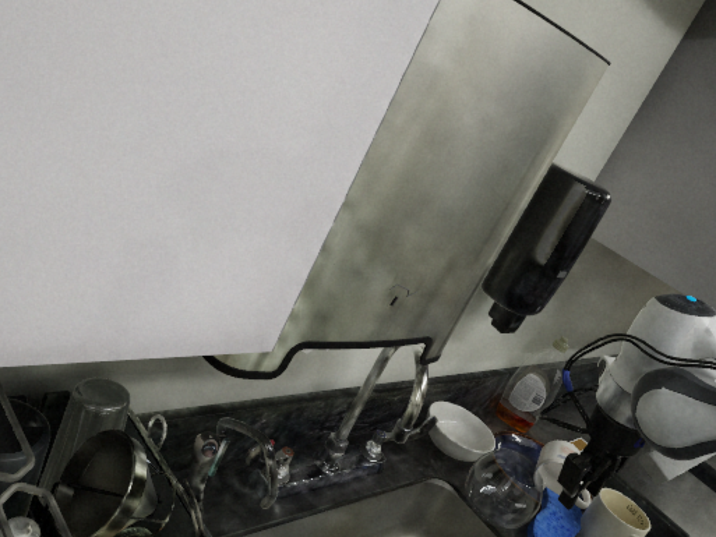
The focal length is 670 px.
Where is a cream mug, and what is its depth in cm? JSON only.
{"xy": [612, 534], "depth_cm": 108.3}
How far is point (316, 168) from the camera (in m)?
0.320
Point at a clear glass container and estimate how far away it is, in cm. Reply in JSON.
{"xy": [501, 481], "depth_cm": 107.1}
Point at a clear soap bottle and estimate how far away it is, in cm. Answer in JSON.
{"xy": [547, 374], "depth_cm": 139.3}
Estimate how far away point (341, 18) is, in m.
0.281
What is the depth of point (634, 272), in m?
1.626
